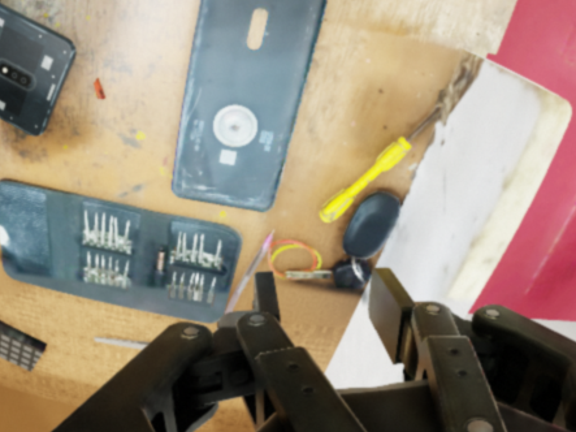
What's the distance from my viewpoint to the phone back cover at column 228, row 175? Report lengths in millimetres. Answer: Somewhere near 315 millimetres.
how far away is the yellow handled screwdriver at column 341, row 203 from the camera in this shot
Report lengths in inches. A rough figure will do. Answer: The camera is 13 inches from the yellow handled screwdriver at column 341, row 203.
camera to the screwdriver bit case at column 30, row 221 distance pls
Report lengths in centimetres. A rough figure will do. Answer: About 32 centimetres from the camera.
